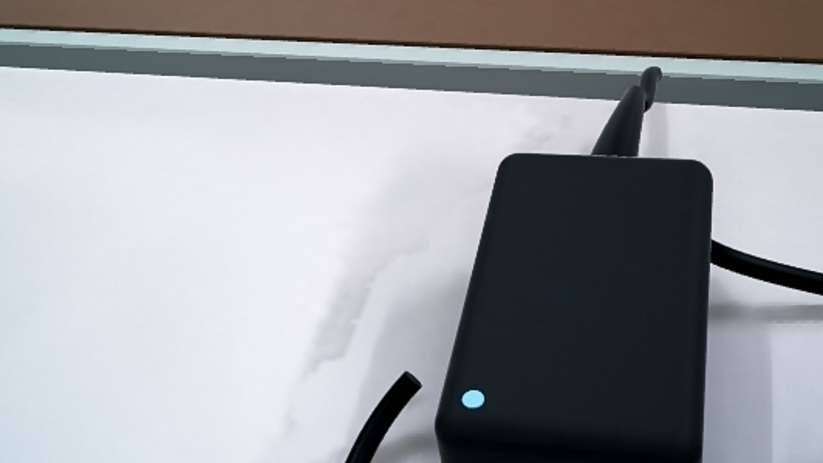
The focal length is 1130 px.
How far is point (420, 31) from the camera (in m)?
0.316
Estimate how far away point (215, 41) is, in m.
0.330
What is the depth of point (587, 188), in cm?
21.7
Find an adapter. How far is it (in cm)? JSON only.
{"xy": [553, 271], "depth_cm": 20.1}
